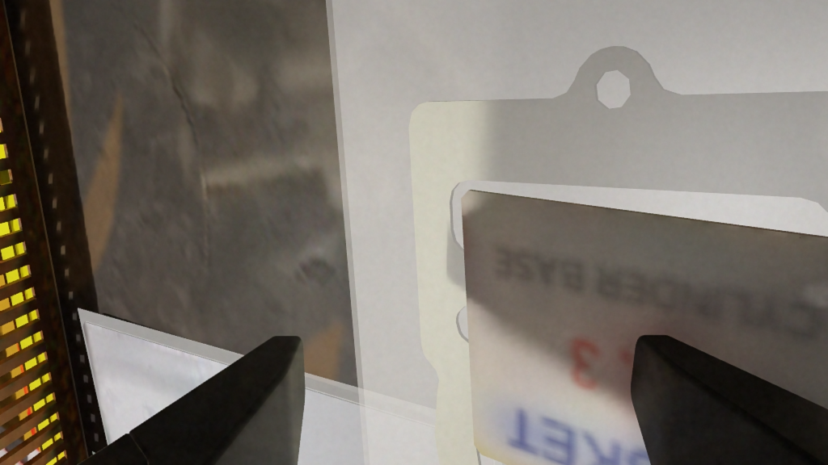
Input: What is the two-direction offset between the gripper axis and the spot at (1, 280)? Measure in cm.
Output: left: 13.8 and down: 4.0
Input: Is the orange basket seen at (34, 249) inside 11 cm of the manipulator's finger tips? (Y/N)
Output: N
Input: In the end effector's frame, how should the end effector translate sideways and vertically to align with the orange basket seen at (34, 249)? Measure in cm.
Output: left: 12.5 and down: 2.9
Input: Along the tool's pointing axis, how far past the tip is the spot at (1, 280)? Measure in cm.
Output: 12.8
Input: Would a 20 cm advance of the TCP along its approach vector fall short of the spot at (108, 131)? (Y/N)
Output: N
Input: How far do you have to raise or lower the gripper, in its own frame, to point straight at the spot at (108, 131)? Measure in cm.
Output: up: 1.3
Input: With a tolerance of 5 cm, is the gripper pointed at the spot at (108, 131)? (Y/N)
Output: N
